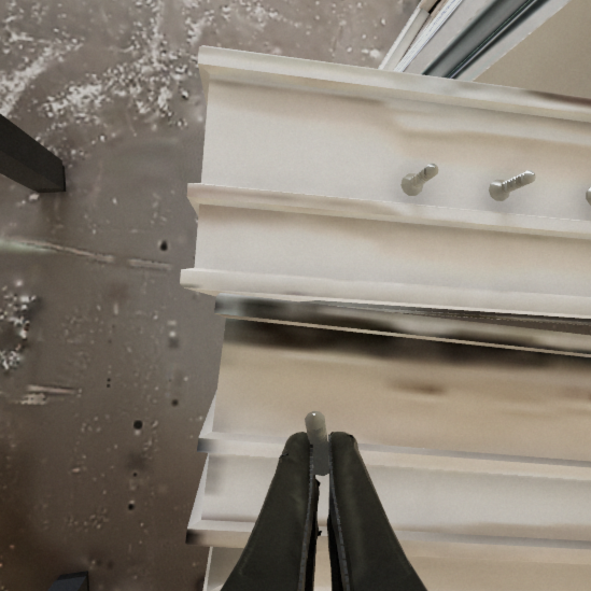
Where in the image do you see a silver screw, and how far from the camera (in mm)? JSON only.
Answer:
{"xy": [498, 190], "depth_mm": 147}

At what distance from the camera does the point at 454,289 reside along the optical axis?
14.9 cm

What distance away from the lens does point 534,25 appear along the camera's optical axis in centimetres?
20.5

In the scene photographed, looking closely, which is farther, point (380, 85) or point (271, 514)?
point (380, 85)

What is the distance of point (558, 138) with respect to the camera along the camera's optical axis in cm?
15.6

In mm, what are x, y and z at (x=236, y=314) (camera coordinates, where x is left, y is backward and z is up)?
(18, -138, -6)

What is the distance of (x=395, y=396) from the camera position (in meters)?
0.146

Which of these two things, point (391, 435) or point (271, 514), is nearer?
point (271, 514)

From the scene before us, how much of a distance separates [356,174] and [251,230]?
4.0 cm

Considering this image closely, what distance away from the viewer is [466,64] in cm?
25.6

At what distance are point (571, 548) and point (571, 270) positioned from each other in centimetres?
9.1

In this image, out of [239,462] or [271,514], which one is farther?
[239,462]

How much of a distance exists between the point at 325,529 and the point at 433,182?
11.7 cm

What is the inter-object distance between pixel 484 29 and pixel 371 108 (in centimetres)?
14.3

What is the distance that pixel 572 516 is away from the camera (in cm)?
15.1

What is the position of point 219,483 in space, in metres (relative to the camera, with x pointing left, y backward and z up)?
(0.023, -0.140, -0.057)

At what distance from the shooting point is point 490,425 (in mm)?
149

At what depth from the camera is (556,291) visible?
0.155 meters
